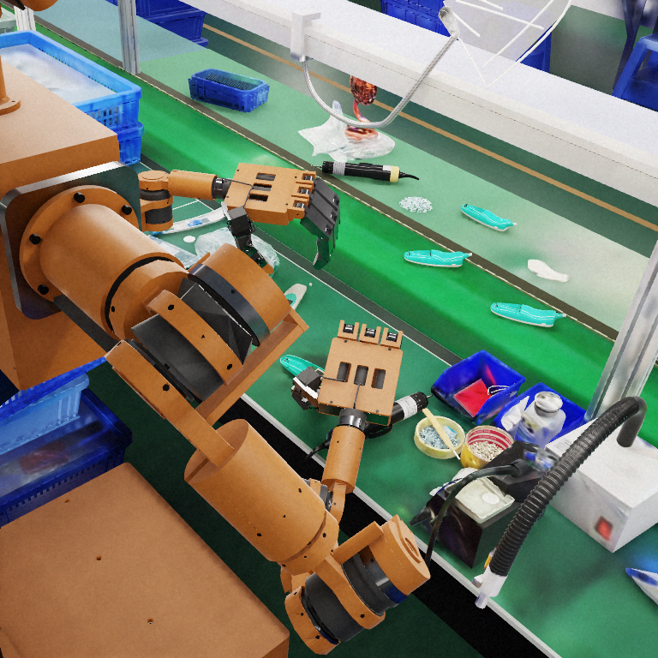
Query: I'd like the distance from the camera to the blue parts bin at column 471, row 367. A rough figure will do.
Result: 1.5 metres
Query: The teal thermometer at column 436, row 255 is how far from the camera? A rough figure will do.
Result: 1.8 metres
Query: Need the camera-distance difference: pixel column 20, row 559 minus the white fume extractor box at column 593, row 489. A rough figure will do.
Result: 0.4 metres
